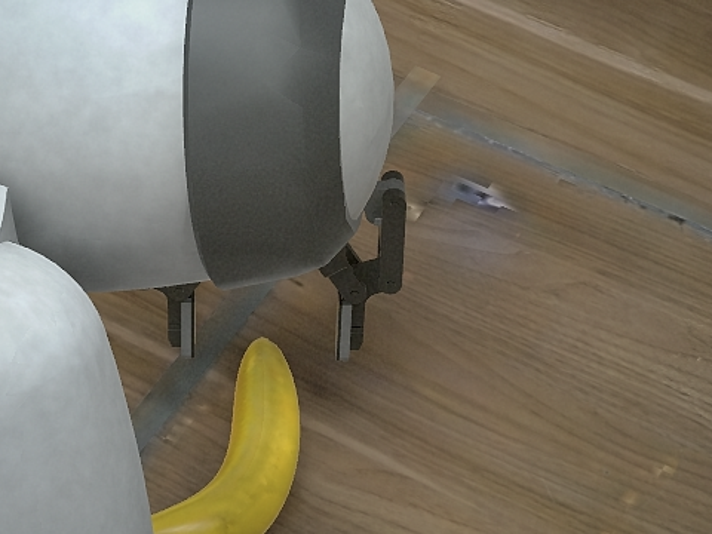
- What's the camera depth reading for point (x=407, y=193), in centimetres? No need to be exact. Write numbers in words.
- one hundred forty-four centimetres
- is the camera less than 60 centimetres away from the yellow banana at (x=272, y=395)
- no
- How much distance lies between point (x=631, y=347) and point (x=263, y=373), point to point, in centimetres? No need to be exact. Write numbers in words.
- twenty-one centimetres
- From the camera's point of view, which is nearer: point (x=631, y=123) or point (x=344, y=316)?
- point (x=344, y=316)
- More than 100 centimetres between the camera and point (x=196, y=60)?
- no
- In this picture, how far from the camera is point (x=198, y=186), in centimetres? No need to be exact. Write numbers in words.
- sixty-two centimetres
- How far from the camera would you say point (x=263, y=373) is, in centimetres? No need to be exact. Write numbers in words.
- one hundred thirty-one centimetres
